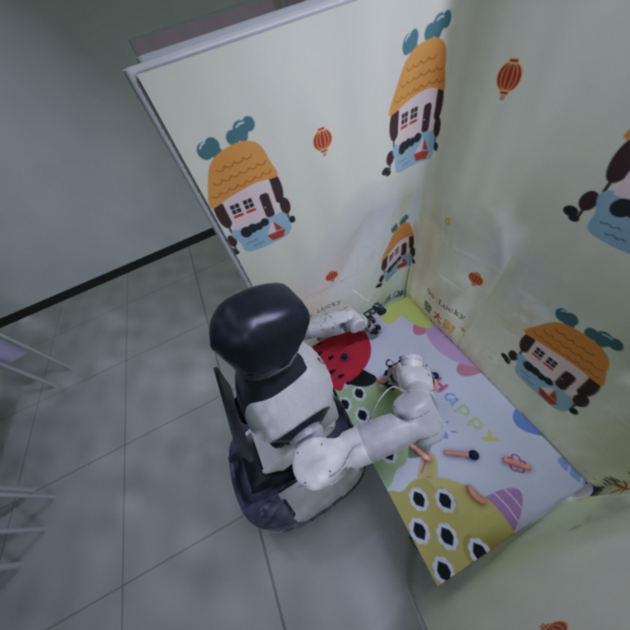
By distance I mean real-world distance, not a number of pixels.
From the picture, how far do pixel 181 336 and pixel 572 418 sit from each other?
2648mm

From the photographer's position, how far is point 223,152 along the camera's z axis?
26.56 inches

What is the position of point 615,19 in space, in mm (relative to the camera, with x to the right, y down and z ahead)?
(497, -489, 434)

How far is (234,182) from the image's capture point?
0.734 metres

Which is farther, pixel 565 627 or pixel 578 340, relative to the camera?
pixel 578 340

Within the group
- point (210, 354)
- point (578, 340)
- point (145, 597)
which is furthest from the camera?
point (210, 354)

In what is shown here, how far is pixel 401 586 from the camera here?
1.261 meters

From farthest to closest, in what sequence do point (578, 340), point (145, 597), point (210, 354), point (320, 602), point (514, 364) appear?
point (210, 354), point (145, 597), point (320, 602), point (514, 364), point (578, 340)

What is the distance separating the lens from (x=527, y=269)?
78.4cm

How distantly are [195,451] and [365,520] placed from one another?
1.181 metres

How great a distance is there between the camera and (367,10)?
1.944 feet

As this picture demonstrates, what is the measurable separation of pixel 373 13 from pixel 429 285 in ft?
3.084

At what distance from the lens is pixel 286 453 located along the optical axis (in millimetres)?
1159

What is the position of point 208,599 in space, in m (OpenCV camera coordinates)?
(-0.551, 1.474, 1.361)

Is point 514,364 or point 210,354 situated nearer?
point 514,364

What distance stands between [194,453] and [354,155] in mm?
2005

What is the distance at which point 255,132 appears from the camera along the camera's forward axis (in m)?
0.670

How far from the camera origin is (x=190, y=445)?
185.1 centimetres

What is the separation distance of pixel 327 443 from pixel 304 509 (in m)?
0.817

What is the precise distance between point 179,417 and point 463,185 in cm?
223.5

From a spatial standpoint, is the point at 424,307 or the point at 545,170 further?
the point at 424,307

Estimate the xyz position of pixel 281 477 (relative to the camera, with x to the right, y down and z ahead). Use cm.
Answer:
(-16.2, 79.5, 128.1)

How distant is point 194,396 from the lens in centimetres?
207.0
